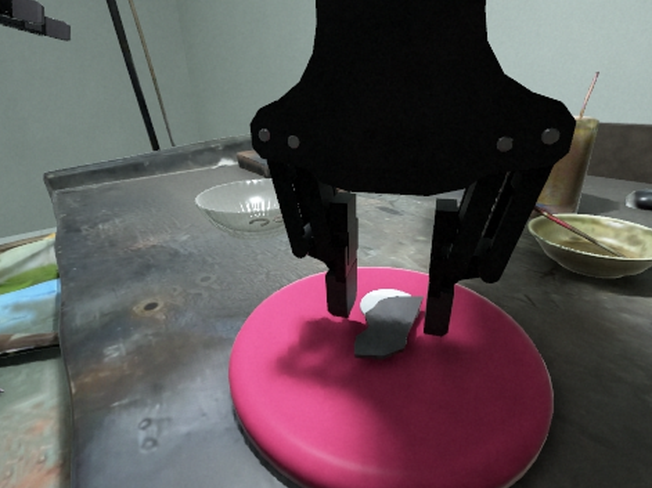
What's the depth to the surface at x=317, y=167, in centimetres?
10.7 centimeters.
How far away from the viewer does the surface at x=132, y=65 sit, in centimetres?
43.6 centimeters.
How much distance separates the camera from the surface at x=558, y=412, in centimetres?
11.8 centimeters.
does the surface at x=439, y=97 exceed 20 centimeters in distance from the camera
No.
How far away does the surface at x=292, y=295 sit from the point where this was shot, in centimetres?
17.3 centimeters.
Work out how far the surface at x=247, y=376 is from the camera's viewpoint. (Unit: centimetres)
12.4 centimeters.
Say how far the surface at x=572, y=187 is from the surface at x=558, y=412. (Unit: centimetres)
21.6 centimeters.
